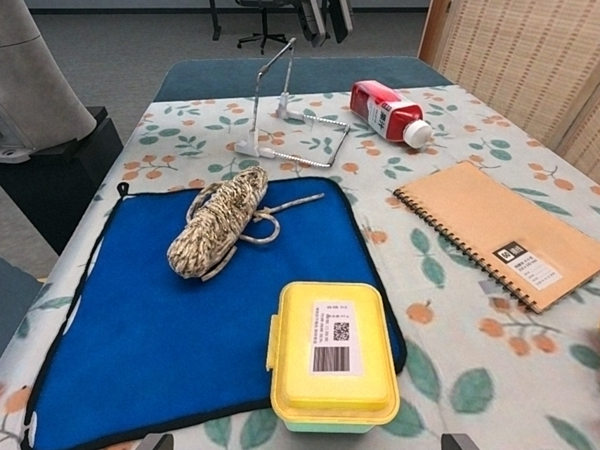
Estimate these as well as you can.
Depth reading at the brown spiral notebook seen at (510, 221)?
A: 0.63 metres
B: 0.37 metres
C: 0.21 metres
B: 0.37 metres
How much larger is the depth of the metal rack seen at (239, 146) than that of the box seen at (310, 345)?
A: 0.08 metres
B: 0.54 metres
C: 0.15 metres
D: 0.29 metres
D: 0.29 metres
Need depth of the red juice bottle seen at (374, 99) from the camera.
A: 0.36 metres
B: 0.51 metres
B: 0.51 metres
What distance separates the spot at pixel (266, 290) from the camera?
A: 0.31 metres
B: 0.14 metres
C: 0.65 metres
A: 0.31 metres
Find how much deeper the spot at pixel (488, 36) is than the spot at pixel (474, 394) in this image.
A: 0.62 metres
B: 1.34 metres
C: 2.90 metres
A: 0.62 metres
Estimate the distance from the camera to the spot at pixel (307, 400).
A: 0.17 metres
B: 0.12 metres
A: 0.17 metres
